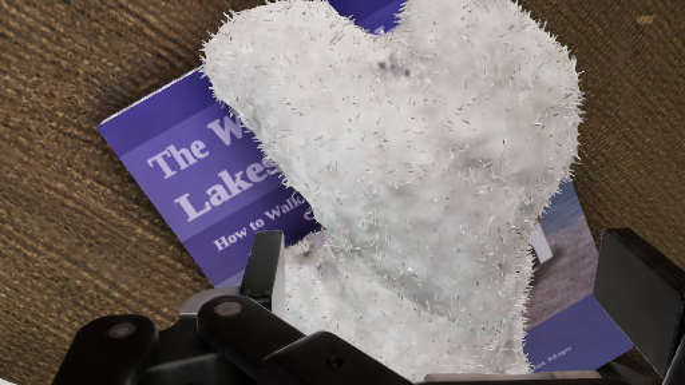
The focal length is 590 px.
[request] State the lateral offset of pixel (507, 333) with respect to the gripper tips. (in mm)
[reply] right: 31 mm
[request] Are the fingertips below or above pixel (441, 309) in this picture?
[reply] above
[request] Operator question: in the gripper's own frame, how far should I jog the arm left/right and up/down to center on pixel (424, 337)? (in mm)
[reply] right: 1 mm / down: 39 mm
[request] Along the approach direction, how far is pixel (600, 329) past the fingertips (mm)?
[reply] 91 mm
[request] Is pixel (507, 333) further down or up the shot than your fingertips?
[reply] down
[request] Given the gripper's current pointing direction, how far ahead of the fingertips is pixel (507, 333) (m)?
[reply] 0.016 m
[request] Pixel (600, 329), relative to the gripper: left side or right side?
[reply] right
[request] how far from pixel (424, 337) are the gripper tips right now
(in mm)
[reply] 40 mm
